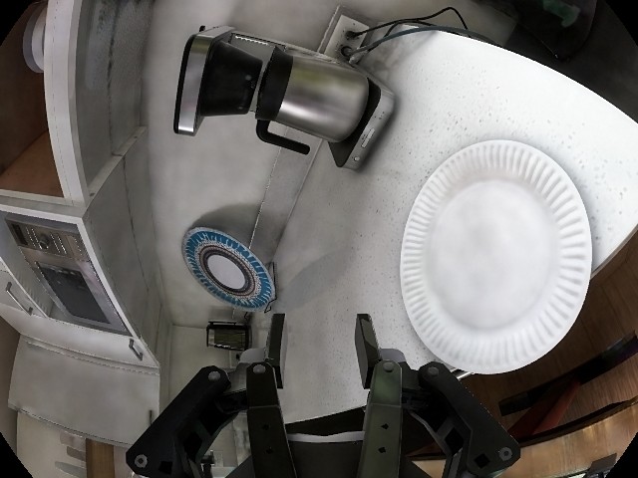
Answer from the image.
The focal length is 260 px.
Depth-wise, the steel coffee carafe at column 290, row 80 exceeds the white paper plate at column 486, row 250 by 0.13 m.
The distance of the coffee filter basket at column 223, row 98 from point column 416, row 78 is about 0.31 m.
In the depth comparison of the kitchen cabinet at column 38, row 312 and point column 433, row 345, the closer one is point column 433, row 345.
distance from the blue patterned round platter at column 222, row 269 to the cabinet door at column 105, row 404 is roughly 0.93 m
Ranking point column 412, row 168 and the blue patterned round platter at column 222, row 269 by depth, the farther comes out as the blue patterned round platter at column 222, row 269.
